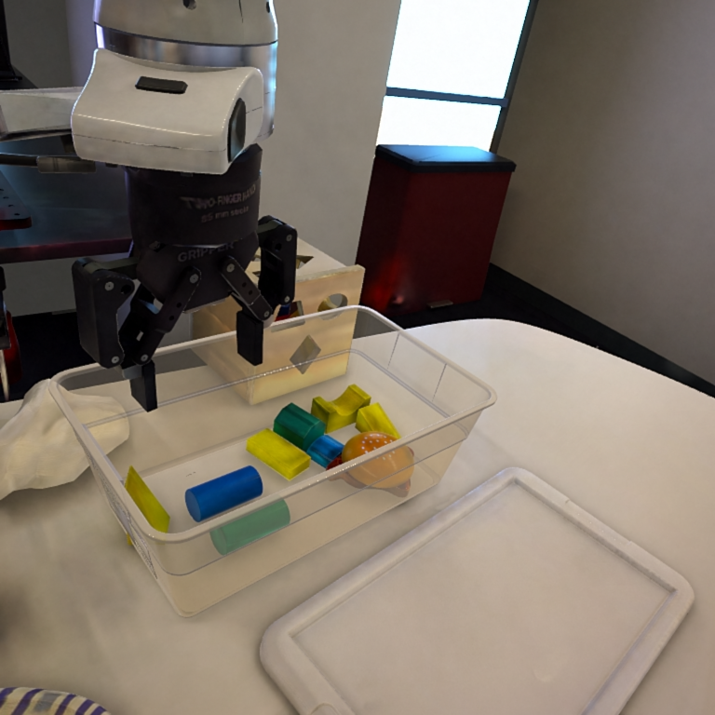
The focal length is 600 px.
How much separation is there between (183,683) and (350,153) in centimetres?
178.2

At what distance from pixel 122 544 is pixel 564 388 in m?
0.580

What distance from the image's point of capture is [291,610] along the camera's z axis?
17.75 inches

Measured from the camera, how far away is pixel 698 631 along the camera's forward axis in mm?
496

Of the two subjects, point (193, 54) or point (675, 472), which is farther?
point (675, 472)

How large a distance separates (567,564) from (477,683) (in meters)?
0.156

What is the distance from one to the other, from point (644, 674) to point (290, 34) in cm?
167.6

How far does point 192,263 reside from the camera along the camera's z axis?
1.167ft

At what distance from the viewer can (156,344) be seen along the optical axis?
0.363 metres

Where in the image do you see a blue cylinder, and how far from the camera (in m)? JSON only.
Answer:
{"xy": [198, 506], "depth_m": 0.488}

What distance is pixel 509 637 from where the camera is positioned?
1.493 feet

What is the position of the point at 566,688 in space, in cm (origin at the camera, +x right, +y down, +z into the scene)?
(14.9, 23.6, 42.7)

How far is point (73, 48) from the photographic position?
1.735m

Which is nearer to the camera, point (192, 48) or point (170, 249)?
point (192, 48)

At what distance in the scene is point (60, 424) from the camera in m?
0.546

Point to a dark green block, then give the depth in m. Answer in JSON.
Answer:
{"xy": [293, 420], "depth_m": 0.593}

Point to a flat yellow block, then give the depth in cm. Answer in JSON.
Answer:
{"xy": [270, 450], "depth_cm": 57.5}

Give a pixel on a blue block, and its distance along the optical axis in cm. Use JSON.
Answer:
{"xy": [326, 452], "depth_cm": 58.7}

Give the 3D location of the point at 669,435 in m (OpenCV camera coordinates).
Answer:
(0.391, 0.097, 0.750)

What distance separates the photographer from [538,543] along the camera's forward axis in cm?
54.5
